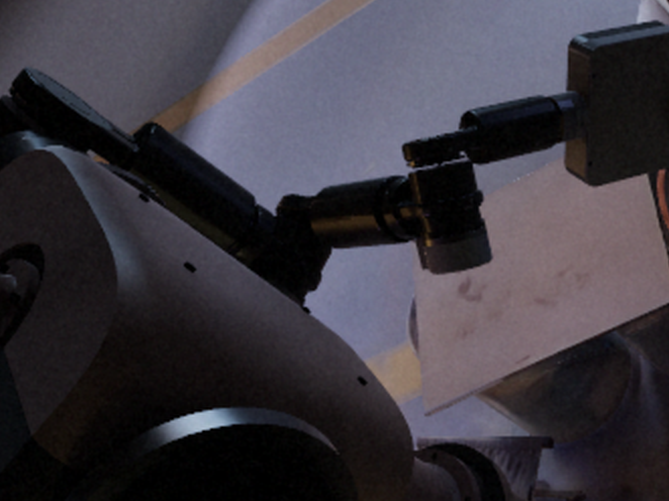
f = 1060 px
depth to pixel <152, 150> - 1030 millimetres.
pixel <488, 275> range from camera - 1999 millimetres.
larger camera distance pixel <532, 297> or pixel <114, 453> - Pixel <532, 297>.
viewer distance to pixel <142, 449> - 527 millimetres.
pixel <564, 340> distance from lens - 1790 millimetres.
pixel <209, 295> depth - 623 millimetres.
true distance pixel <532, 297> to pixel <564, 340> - 128 millimetres.
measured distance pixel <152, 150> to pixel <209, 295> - 435 millimetres.
